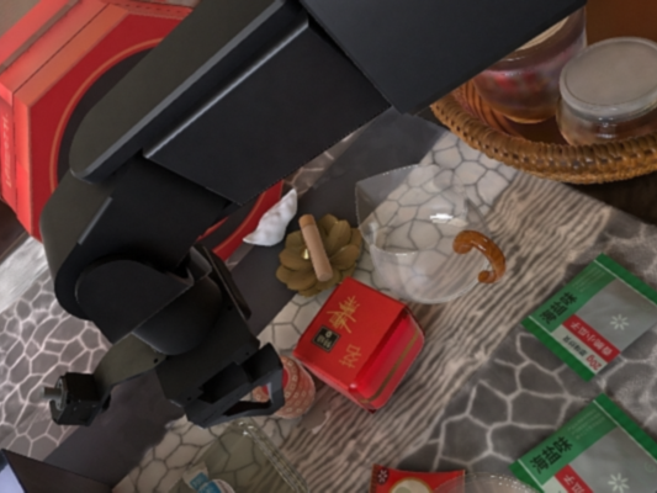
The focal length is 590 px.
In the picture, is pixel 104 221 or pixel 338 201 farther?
pixel 338 201

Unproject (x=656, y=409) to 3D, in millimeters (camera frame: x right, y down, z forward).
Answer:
(216, 108, 391)

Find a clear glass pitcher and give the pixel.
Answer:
[452,238]

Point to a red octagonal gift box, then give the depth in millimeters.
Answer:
(73,24), 487 millimeters

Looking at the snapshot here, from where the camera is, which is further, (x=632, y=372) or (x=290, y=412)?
(x=290, y=412)

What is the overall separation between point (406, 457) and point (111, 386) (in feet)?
0.720

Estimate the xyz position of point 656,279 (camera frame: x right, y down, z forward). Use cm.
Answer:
(24.2, 2.4, 43.7)

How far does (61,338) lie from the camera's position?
67.0 cm

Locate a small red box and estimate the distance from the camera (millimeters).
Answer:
(380, 338), 436 millimeters

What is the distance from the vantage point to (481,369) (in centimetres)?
45.3

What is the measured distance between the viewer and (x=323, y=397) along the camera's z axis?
494 mm

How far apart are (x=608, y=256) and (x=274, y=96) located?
1.075 ft

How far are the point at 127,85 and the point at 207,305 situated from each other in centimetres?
14.3

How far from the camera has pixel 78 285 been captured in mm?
288

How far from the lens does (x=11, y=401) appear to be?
0.647 metres

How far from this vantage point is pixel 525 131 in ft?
1.808

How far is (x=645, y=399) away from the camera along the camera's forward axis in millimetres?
397

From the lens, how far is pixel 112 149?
26.5cm

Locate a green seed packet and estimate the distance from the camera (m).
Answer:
(612, 319), 0.429 m

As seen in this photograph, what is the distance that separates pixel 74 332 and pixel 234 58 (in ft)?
1.749

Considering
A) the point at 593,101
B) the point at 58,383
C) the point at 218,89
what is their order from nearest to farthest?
the point at 218,89, the point at 58,383, the point at 593,101
